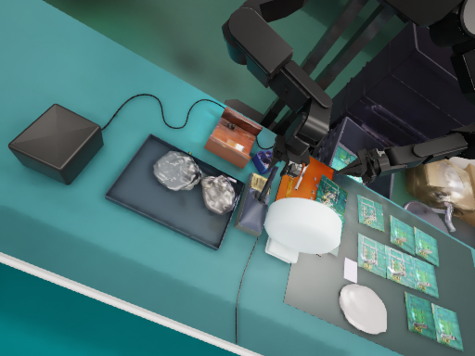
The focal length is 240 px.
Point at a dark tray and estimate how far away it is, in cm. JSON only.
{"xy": [136, 191], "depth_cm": 66.6}
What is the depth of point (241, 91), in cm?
207.6
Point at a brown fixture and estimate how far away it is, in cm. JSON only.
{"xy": [228, 137], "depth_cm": 84.5}
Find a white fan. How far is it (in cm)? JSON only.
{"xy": [312, 222], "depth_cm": 57.8}
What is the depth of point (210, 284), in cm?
64.0
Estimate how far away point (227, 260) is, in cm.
68.3
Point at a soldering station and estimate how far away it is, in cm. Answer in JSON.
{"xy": [61, 137], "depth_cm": 56.2}
